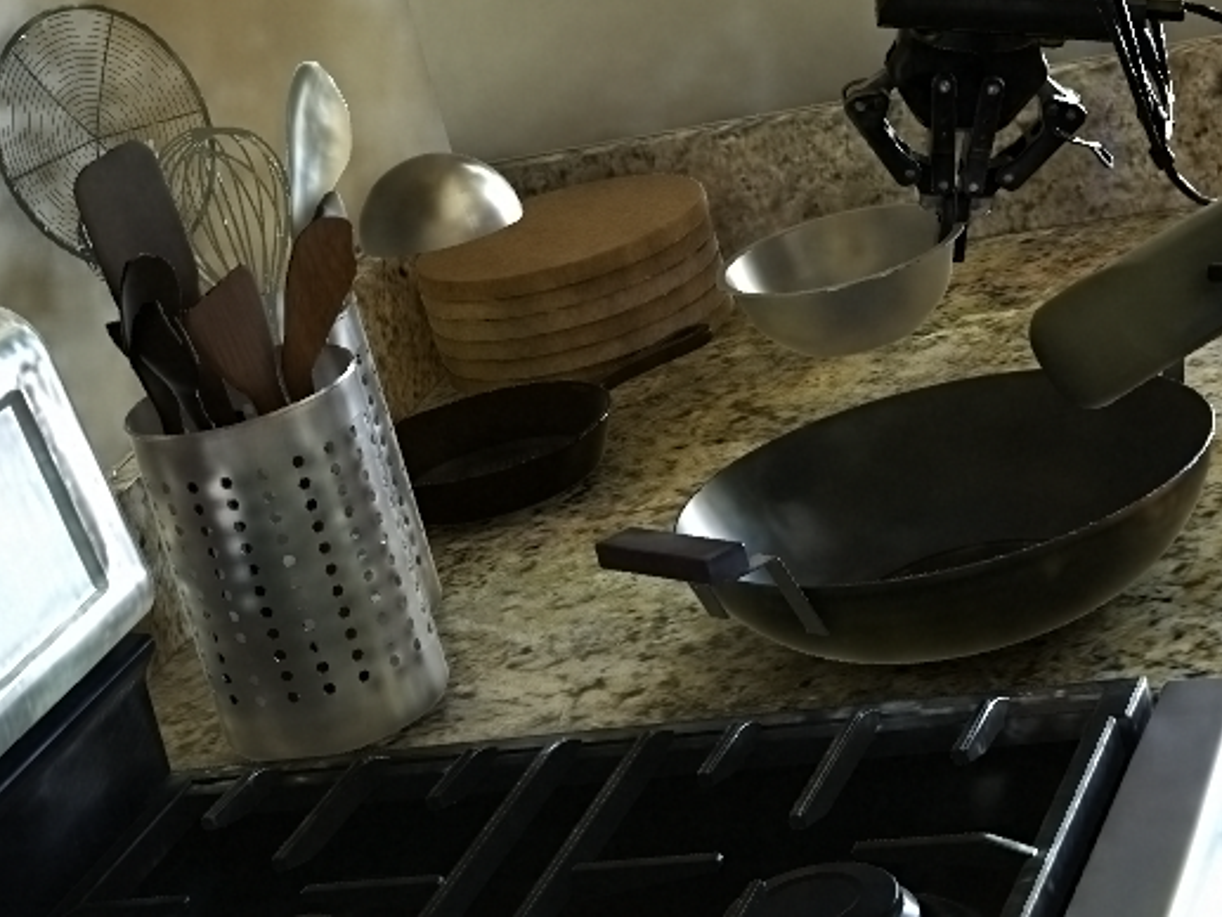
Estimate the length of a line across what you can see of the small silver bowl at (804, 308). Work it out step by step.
True span: about 11.3 cm
Edge pixels: (743, 309), (952, 257)
Span in pixels = sqrt((952 - 743)^2 + (309 - 257)^2) = 215 px
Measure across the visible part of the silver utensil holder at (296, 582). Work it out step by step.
True span: about 11.8 cm
Edge pixels: (179, 593), (403, 519)
Span in pixels = sqrt((403 - 179)^2 + (593 - 519)^2) = 236 px
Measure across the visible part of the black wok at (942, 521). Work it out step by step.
True span: about 26.0 cm
Edge pixels: (688, 585), (1212, 454)
Span in pixels = sqrt((1212 - 688)^2 + (585 - 454)^2) = 540 px
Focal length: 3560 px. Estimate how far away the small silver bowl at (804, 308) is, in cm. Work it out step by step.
Depth = focal length * true span / span in pixels = 3560 * 11.3 / 215 = 187.1 cm
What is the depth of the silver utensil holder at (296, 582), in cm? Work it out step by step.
Depth = focal length * true span / span in pixels = 3560 * 11.8 / 236 = 178.0 cm
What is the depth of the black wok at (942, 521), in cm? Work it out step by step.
Depth = focal length * true span / span in pixels = 3560 * 26.0 / 540 = 171.4 cm
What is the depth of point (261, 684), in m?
1.771
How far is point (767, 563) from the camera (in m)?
1.613
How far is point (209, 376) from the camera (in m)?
1.824
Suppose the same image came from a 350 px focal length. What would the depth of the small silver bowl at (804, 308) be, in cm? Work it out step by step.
Depth = focal length * true span / span in pixels = 350 * 11.3 / 215 = 18.4 cm
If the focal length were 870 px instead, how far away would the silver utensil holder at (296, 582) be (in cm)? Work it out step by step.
Depth = focal length * true span / span in pixels = 870 * 11.8 / 236 = 43.5 cm
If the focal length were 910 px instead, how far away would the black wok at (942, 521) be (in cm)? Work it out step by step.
Depth = focal length * true span / span in pixels = 910 * 26.0 / 540 = 43.8 cm
